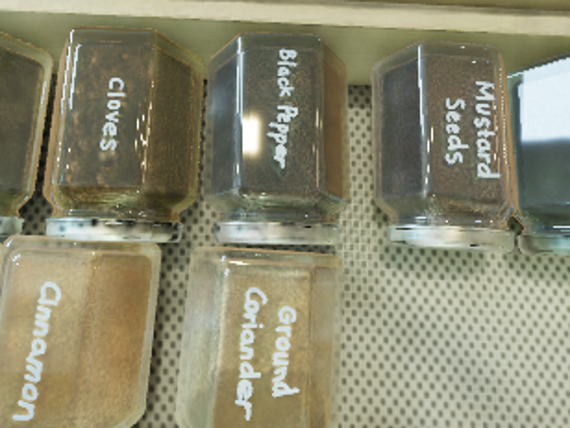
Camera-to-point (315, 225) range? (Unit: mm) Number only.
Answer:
202
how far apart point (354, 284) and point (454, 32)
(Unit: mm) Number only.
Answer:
146
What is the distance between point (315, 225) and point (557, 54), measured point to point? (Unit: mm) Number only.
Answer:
157
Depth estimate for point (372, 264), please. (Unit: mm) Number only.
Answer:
266
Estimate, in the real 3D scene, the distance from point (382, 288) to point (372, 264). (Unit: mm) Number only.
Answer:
14
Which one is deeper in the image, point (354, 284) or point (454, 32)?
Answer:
point (354, 284)
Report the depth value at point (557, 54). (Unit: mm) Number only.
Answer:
221
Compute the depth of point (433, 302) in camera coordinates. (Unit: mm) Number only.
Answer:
267
